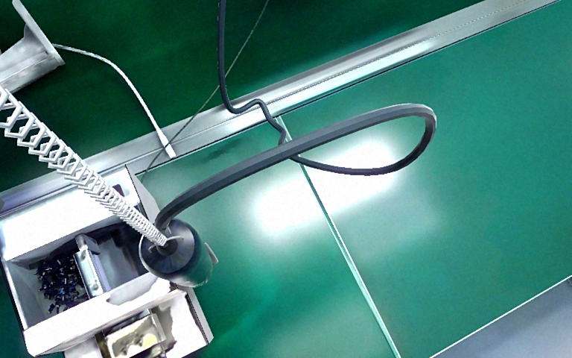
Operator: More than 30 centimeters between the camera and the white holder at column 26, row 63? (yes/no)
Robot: Yes.
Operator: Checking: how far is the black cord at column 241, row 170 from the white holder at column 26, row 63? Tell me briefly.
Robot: Around 48.9 centimeters, point to point.
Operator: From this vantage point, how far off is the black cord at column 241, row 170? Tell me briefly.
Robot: Roughly 18.5 centimeters from the viewpoint.
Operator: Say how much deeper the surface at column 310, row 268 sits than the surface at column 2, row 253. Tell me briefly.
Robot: By about 16.8 centimeters.
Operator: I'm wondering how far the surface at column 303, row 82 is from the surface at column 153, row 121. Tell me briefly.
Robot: Just about 21.4 centimeters.
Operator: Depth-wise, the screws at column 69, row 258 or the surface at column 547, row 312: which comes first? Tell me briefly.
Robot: It's the screws at column 69, row 258.
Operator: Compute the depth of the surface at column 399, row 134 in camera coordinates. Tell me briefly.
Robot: Depth: 62.1 centimeters.
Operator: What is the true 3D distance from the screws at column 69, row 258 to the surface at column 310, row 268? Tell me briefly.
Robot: ~27.7 centimeters
